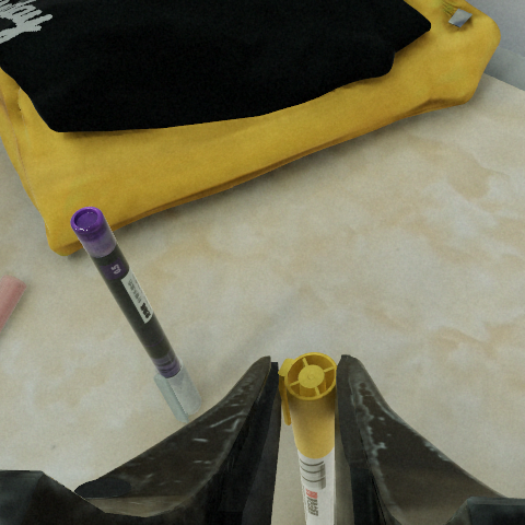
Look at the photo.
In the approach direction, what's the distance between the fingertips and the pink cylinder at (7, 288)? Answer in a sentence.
To be level with the pink cylinder at (7, 288), the gripper must still advance 127 mm.

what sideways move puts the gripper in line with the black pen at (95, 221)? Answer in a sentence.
For the fingers to line up with the black pen at (95, 221), the hand should shift 64 mm to the left.

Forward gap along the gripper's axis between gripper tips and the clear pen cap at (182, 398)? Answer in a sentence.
Projected onto the approach axis, the distance from the fingertips to the clear pen cap at (182, 398) comes to 63 mm.

